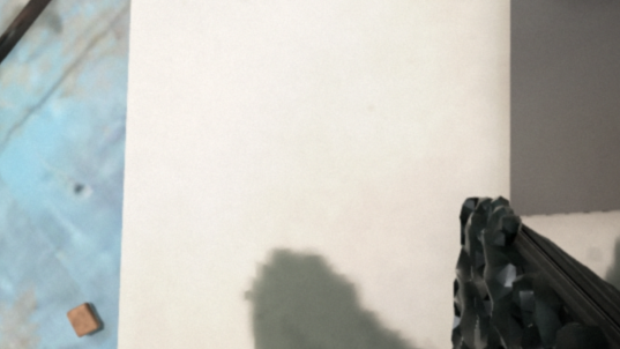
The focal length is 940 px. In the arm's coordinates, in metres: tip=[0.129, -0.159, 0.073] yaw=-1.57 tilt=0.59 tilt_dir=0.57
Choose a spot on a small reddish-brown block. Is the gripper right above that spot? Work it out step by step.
Small reddish-brown block: at (88, 318)
Going straight down, the gripper lands at: (308, 153)
Offset right in the image ≈ -0.067 m
Offset up in the image ≈ -0.055 m
Image right, in the arm's axes = (cos(yaw), sin(yaw)) = (cos(-1.57), sin(-1.57)) = (0.001, -1.000)
Image up, in the arm's axes = (-sin(yaw), cos(yaw)) = (1.000, 0.001)
Move = offset right × image right + offset up × image up = -0.067 × (0.001, -1.000) + (-0.055) × (1.000, 0.001) = (-0.055, 0.067) m
New position = tip + move = (0.129, -0.159) + (-0.055, 0.067) = (0.074, -0.092) m
Distance to move = √((-0.055)² + 0.067²) = 0.087 m
Lined up (within 0.02 m)? 0.087 ≥ 0.02, so no
